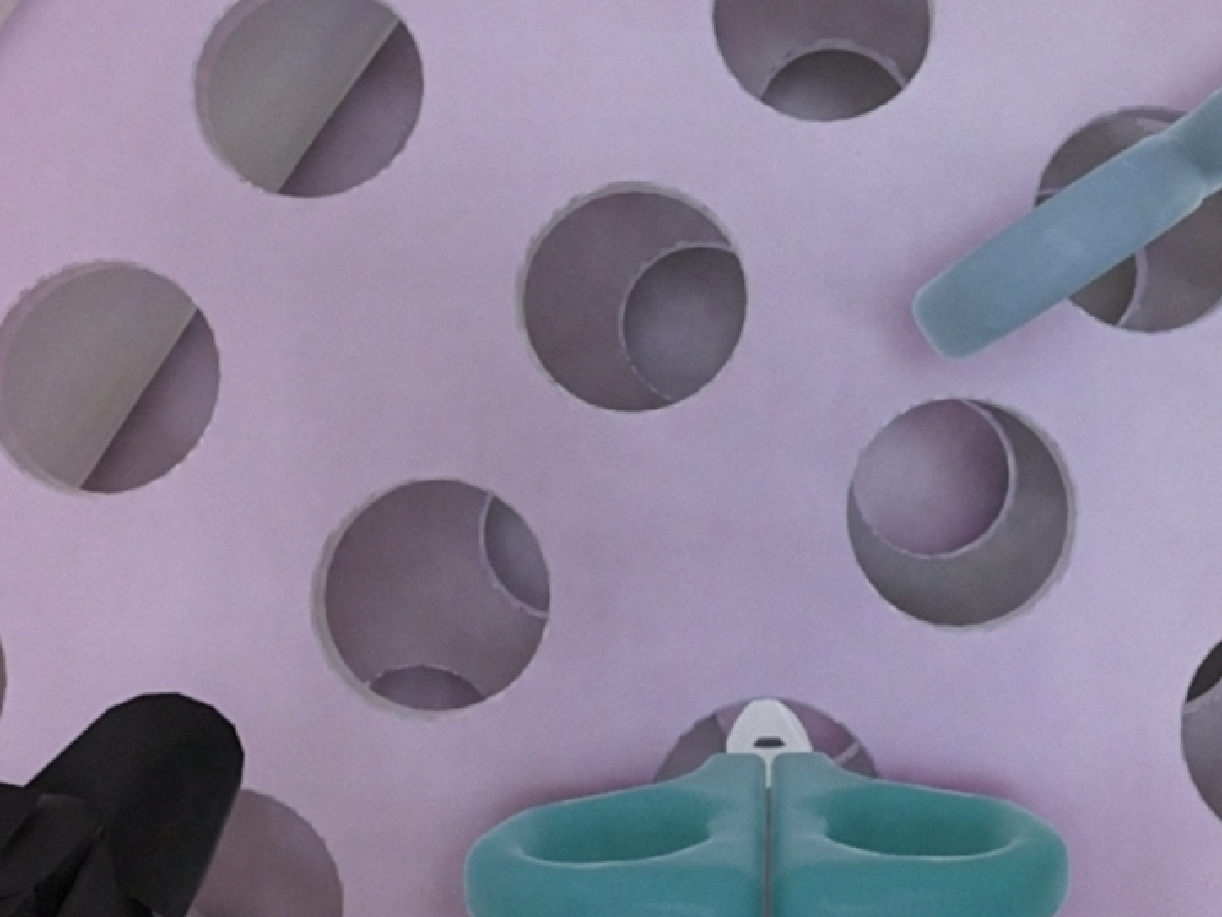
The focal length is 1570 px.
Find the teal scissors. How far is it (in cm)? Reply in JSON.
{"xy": [932, 853], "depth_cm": 16.0}
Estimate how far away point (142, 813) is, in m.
0.089
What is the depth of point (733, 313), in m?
0.284
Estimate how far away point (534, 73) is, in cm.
17.8
